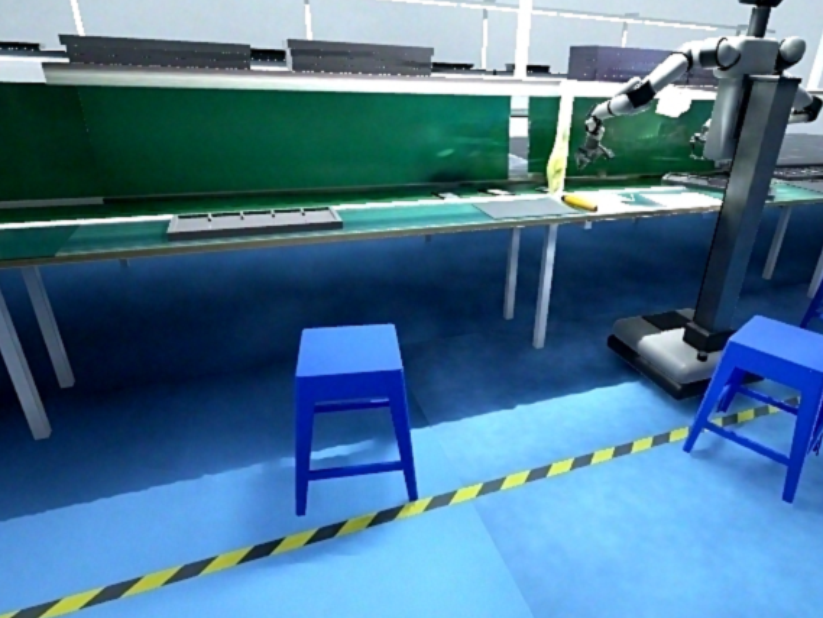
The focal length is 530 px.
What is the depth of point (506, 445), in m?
1.89
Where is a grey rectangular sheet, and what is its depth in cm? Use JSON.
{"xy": [515, 210], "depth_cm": 197.2}
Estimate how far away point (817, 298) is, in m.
2.72
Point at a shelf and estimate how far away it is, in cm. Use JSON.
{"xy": [281, 77], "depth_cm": 169.0}
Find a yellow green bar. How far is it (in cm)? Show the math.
Location: (561, 138)
Opposite edges: (553, 195), (565, 95)
Size in pixels = √((565 − 553)² + (195 − 95)²) = 101 px
True size ≈ 38.8 cm
Distance from the camera = focal length × true size ÷ size in pixels = 530 × 38.8 ÷ 101 = 203.6 cm
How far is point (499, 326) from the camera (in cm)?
274.4
